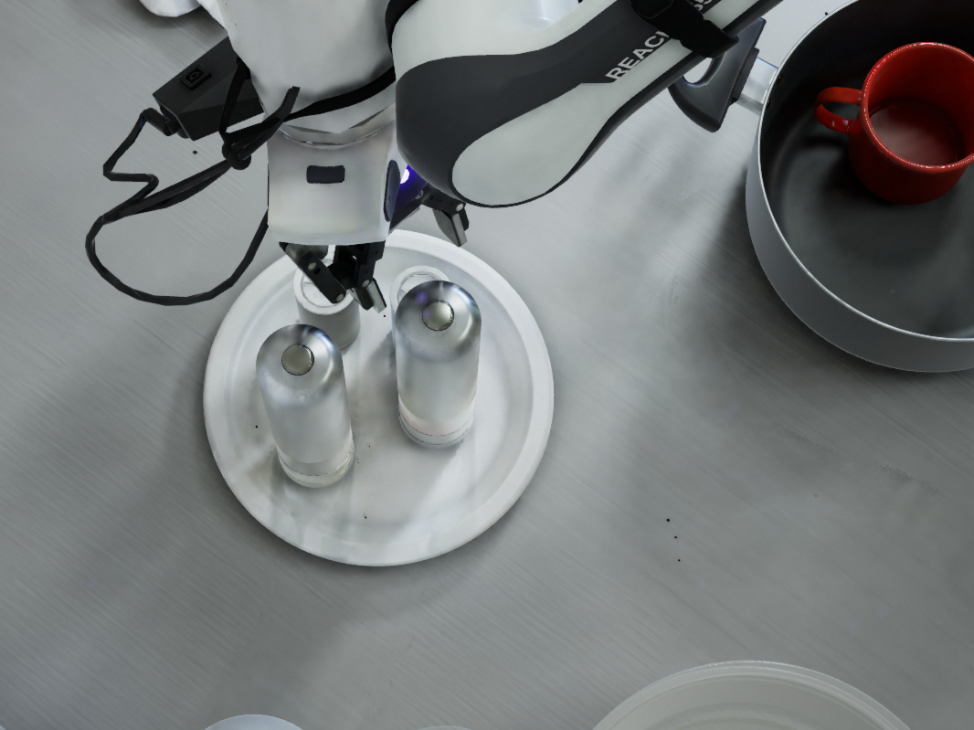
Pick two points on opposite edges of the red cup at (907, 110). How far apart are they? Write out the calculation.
True span ~ 10.3 cm
Endpoints: (879, 60), (952, 188)
Span in pixels = sqrt((952 - 879)**2 + (188 - 60)**2) = 147 px
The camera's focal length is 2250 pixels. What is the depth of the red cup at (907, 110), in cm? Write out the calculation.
Depth = focal length * true span / span in pixels = 2250 * 10.3 / 147 = 157.7 cm
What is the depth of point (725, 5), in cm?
103.2
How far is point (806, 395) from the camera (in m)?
1.49
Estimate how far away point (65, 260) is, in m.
1.53
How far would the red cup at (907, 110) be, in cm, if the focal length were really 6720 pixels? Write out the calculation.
Depth = focal length * true span / span in pixels = 6720 * 10.3 / 147 = 470.9 cm
